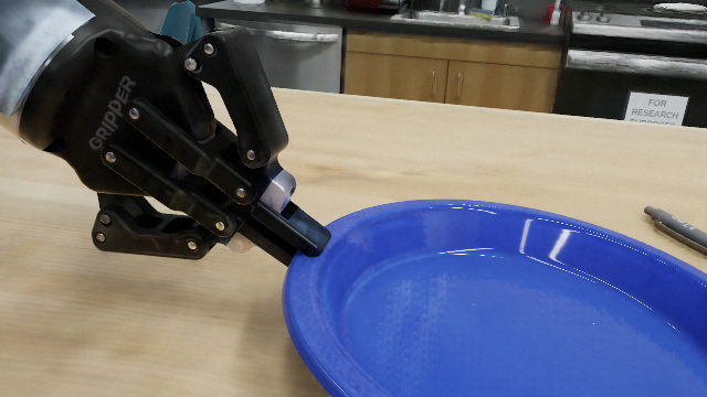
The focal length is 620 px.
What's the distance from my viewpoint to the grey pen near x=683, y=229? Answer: Approximately 0.405 m.
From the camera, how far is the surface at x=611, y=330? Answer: I'd estimate 0.301 m.
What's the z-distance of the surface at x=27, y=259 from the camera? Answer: About 0.350 m from the camera.
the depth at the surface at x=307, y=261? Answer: Roughly 0.280 m from the viewpoint.
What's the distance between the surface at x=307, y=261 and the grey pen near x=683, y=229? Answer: About 0.266 m.
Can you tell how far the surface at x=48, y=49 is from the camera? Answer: About 0.249 m.
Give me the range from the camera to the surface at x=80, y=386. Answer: That's 0.256 m.
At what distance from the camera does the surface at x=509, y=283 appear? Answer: Somewhere near 0.331 m.
